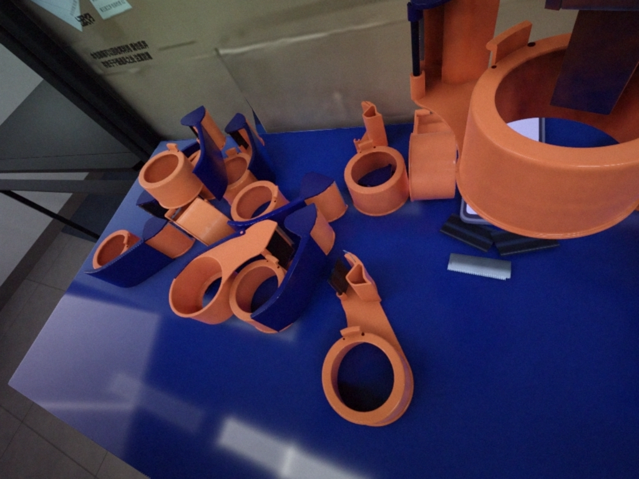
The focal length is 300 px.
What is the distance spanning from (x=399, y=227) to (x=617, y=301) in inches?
8.22

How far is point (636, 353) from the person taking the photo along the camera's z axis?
24.5 cm

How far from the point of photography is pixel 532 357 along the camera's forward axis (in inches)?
10.53

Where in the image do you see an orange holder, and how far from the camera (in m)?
[362,287], 0.299 m

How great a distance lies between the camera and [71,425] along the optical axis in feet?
1.333

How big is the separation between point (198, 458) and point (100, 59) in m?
0.643

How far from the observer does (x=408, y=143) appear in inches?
17.05

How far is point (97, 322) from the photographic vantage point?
482mm

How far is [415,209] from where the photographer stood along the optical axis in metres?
0.378

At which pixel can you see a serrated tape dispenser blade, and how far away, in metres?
(495, 270), 0.307 metres

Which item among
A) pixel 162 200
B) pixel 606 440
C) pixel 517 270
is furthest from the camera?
pixel 162 200

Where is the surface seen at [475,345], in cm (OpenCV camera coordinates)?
(14.9, 10.2, 28.7)

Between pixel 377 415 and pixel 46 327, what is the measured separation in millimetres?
589

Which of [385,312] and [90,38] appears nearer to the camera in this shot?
[385,312]

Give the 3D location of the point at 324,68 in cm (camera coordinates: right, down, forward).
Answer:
(0.7, -23.6, 41.5)

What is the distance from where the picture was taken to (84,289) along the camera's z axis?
53.3cm

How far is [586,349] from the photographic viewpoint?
25.7 cm

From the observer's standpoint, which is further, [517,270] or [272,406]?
[272,406]

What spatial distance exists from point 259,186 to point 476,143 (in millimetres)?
354
